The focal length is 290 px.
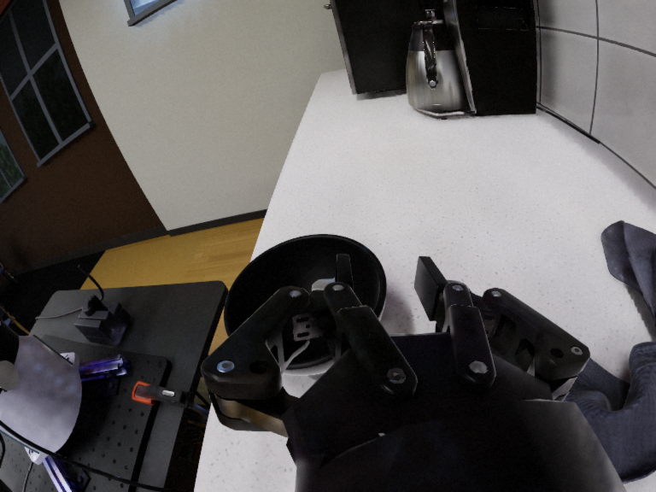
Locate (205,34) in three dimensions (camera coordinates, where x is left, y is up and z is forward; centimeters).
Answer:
(67.4, 116.2, 122.5)

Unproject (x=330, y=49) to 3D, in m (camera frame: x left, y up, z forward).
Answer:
(-0.011, 1.031, 1.302)

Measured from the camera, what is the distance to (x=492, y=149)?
416 millimetres

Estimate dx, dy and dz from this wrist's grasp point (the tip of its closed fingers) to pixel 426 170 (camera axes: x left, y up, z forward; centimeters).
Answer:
(-11.3, 12.5, 23.3)

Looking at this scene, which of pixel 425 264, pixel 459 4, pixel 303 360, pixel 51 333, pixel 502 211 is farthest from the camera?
pixel 51 333

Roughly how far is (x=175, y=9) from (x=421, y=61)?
4.975 ft

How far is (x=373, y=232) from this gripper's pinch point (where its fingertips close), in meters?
0.161

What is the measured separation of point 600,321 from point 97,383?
24.48 inches

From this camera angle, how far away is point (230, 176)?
1.851m

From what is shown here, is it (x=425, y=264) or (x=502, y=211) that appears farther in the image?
(x=502, y=211)

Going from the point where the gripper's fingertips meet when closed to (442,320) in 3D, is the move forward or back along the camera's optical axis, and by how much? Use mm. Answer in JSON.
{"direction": "back", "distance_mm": 44}

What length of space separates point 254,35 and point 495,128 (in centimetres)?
138.1

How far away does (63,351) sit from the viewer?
378 millimetres

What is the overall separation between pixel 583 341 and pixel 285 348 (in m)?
0.235

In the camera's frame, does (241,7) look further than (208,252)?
No

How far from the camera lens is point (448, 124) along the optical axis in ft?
1.711

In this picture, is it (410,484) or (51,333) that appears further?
(51,333)

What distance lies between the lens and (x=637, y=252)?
0.503ft

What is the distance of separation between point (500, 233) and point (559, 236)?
0.236ft

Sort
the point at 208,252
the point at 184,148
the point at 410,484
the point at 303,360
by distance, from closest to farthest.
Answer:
the point at 410,484
the point at 303,360
the point at 184,148
the point at 208,252

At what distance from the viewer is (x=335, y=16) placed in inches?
23.42

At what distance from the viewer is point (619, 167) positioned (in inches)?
12.04

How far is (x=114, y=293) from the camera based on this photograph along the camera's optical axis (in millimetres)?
494

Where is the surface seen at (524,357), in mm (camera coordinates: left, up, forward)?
(-86, -49, 103)

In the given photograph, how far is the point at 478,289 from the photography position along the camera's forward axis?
0.782ft

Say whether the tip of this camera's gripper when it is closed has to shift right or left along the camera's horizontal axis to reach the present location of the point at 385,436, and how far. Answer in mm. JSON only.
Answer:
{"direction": "left", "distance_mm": 22}

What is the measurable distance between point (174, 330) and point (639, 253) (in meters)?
0.566
